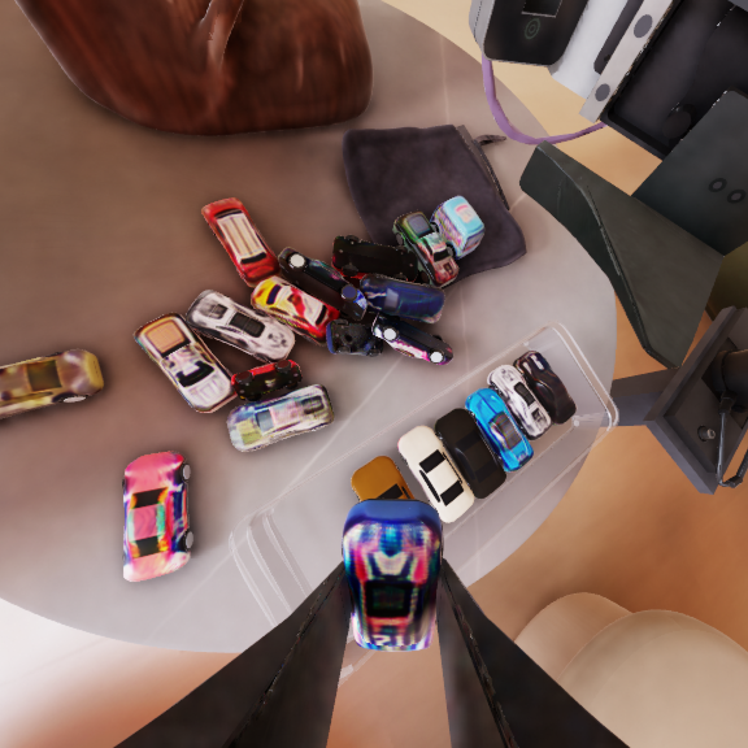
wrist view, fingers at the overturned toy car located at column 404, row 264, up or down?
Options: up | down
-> up
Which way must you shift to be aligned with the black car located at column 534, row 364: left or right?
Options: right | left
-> right
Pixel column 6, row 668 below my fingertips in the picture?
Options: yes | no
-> yes
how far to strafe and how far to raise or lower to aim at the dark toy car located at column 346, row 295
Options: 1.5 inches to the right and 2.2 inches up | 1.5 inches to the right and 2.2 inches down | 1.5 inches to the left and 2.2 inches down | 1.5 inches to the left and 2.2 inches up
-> 1.5 inches to the left and 2.2 inches up
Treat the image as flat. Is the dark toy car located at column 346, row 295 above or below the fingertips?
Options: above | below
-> above
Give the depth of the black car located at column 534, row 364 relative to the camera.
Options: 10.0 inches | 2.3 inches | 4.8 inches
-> 10.0 inches
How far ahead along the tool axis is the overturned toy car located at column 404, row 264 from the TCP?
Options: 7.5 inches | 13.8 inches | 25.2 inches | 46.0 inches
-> 7.5 inches
